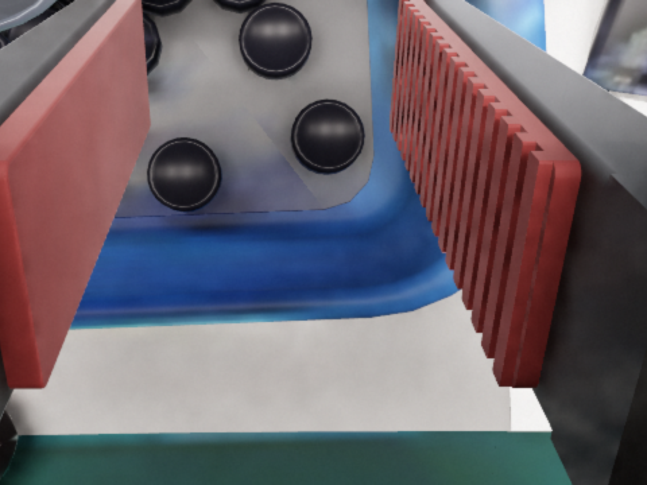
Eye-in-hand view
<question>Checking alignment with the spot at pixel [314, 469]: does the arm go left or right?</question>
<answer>right</answer>
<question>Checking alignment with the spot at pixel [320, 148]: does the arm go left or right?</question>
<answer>right</answer>
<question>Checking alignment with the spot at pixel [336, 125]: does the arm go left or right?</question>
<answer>right</answer>
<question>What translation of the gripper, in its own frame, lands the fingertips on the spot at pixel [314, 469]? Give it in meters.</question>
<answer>right by 0.01, then down by 0.10, then forward by 0.01</answer>
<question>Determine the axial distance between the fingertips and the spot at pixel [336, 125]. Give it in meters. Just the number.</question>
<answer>0.04</answer>
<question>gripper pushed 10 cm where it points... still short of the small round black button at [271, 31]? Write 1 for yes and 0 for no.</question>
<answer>0</answer>
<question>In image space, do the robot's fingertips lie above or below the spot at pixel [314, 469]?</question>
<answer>above</answer>
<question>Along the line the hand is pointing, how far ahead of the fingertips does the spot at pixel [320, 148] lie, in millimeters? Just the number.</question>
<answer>38</answer>
